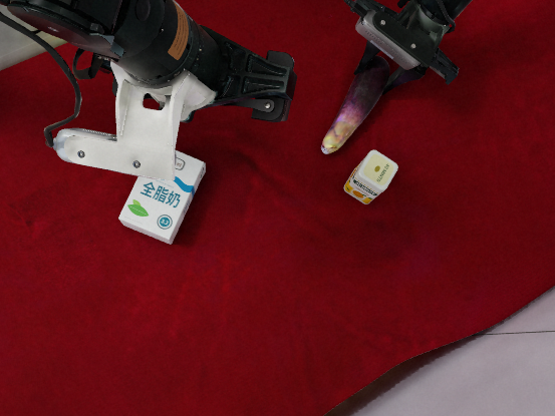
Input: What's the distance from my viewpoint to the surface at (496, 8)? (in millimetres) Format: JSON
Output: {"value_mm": 954}
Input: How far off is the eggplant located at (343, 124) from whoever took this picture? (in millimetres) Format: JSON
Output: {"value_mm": 845}
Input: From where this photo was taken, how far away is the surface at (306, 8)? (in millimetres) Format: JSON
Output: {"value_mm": 910}
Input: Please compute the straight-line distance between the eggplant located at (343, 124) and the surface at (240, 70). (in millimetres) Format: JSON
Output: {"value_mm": 377}
